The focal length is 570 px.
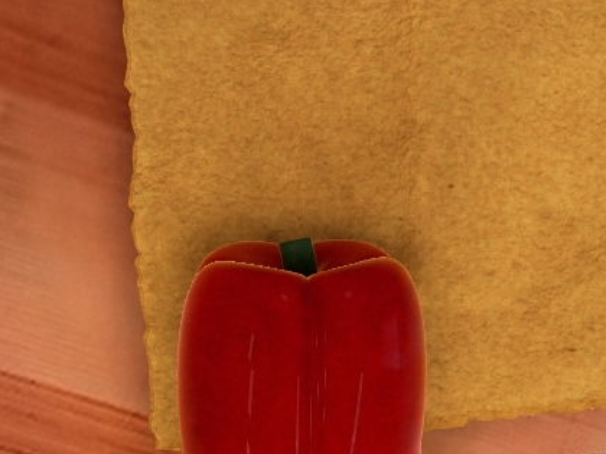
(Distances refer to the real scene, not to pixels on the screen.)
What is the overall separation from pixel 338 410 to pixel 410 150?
5.7 cm

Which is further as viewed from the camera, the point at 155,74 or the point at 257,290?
the point at 155,74

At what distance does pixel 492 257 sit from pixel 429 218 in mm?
18

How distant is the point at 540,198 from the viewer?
0.411ft

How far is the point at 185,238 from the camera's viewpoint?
0.402ft

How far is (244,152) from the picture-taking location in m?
0.12

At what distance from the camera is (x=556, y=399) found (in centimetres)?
12.9

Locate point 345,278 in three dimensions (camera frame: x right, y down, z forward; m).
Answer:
(0.007, 0.008, 0.089)

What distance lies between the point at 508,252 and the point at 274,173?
0.06 m

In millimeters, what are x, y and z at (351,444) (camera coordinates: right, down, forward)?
(7, 33, 89)

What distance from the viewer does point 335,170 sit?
0.12 m

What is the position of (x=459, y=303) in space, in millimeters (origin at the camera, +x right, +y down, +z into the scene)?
(35, 17, 128)

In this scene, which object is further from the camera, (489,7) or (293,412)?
(489,7)

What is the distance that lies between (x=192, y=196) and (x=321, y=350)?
5.0cm

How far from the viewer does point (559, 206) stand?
12.6 centimetres

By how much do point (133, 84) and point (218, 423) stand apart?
0.237ft

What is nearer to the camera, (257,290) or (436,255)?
(257,290)

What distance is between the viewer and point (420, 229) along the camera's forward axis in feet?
0.40

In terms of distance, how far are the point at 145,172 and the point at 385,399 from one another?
0.224ft

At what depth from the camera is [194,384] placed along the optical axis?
0.301ft

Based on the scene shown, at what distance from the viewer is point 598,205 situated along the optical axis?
125 millimetres
